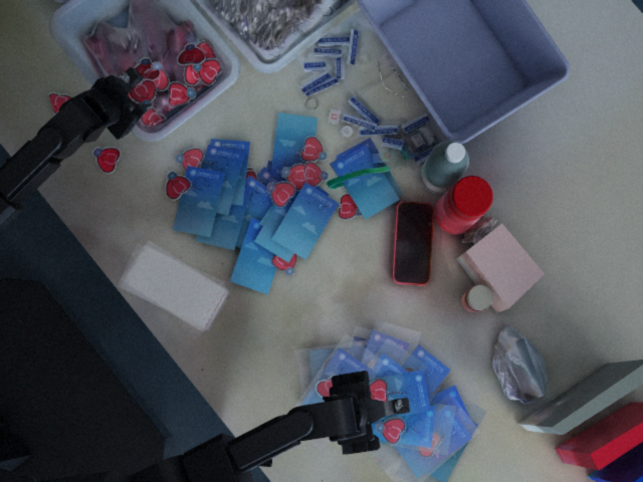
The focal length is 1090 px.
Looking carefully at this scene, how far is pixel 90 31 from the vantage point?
2210 millimetres

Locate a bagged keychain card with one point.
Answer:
(392, 355)

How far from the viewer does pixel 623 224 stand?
87.07 inches

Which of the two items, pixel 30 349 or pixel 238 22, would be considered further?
pixel 30 349

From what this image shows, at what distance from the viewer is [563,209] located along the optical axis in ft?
7.251

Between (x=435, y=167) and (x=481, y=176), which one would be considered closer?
(x=435, y=167)

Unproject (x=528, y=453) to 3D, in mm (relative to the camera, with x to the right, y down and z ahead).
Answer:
(406, 415, 2136)

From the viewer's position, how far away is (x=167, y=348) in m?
2.132

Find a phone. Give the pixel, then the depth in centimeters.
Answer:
[410,218], 217.8 centimeters

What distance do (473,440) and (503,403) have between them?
9.4 cm

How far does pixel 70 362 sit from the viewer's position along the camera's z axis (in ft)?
8.527

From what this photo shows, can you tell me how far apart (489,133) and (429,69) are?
0.586 feet

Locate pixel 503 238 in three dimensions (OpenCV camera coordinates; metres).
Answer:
(0.348, -0.005, 2.083)

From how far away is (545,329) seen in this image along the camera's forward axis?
2.173 m

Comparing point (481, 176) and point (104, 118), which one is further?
point (481, 176)

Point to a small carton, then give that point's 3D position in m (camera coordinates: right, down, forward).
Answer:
[489, 266], at (0.319, 0.049, 2.074)

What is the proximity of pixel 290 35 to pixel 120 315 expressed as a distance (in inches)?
40.86

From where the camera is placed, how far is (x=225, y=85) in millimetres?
2127

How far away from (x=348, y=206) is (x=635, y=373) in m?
0.642

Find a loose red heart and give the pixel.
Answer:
(113, 156)

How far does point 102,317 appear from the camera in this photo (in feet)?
9.412
